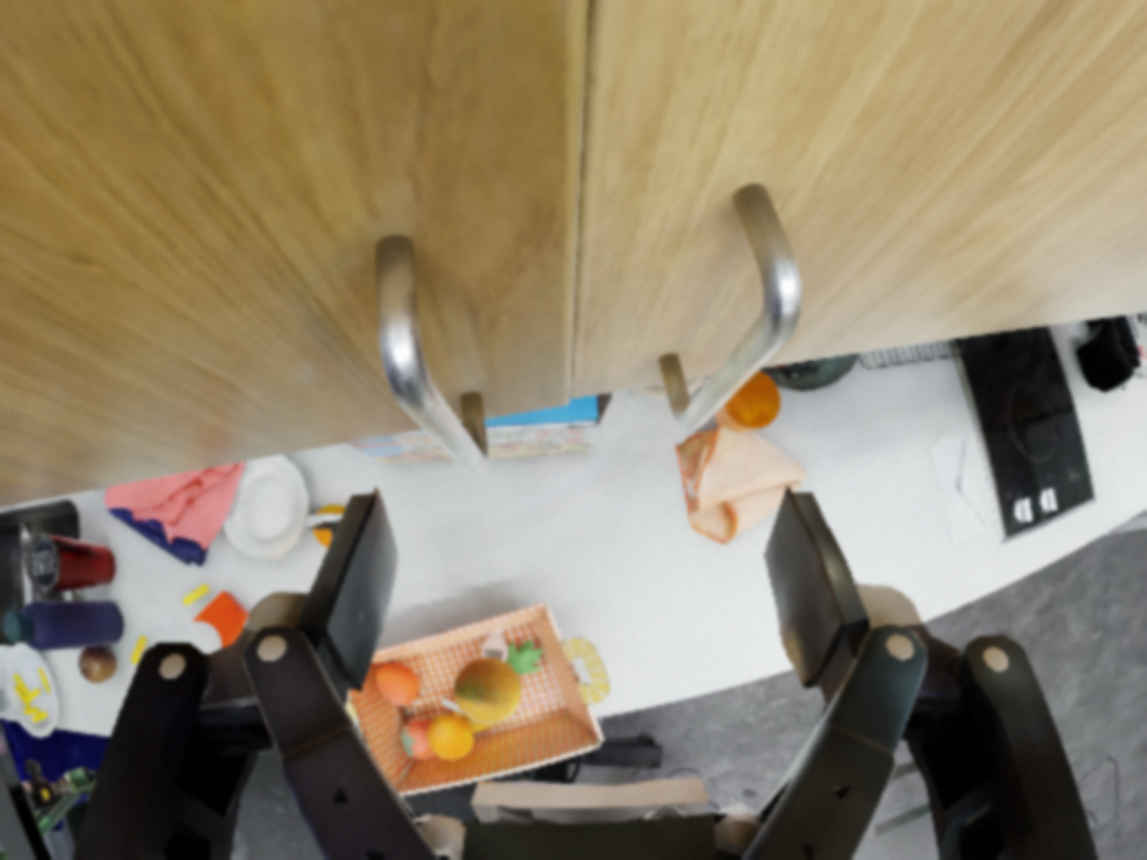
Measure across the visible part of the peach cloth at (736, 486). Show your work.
Physical span ≈ 15.3 cm
Opposite edges: (688, 438), (766, 516)
Span in the image = √((766 - 688)² + (516 - 438)²) = 110 px
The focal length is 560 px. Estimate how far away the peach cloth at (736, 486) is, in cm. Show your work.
Distance from the camera = focal length × physical span / span in the image = 560 × 15.3 / 110 = 77.9 cm
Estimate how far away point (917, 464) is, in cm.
75.2
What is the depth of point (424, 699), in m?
0.66
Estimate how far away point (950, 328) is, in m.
0.23
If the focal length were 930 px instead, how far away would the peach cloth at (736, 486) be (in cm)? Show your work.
Distance from the camera = focal length × physical span / span in the image = 930 × 15.3 / 110 = 129.4 cm
